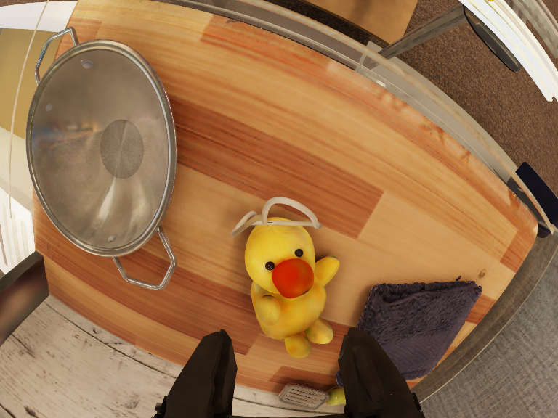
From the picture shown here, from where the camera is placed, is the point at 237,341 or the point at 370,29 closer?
the point at 237,341

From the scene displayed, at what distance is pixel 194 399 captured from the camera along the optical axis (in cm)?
6.1

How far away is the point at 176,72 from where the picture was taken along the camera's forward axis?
0.328 ft

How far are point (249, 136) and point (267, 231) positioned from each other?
4.5 cm

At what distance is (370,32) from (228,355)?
0.542 meters

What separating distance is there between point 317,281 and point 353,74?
0.331 feet

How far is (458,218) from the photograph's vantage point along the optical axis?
0.412 ft

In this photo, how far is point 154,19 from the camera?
89 millimetres

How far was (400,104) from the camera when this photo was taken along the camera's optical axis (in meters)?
0.105

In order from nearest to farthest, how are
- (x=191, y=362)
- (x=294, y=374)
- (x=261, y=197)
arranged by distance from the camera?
1. (x=191, y=362)
2. (x=261, y=197)
3. (x=294, y=374)

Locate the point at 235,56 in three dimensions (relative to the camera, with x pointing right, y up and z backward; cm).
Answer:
(-2.0, 7.1, -9.9)

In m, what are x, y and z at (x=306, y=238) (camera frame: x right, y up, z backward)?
(0.012, -0.013, -0.111)

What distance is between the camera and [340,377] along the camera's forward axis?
0.159 meters

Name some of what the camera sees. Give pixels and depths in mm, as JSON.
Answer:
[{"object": "yellow plush toy", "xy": [273, 256], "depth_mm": 99}, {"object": "silver metal container", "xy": [81, 104], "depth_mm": 94}, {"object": "purple cloth", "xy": [405, 337], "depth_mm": 150}]

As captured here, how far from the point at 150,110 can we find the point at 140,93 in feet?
0.034

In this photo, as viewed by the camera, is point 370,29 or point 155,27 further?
point 370,29

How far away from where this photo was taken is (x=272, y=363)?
6.52 inches

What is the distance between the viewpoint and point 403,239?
130mm
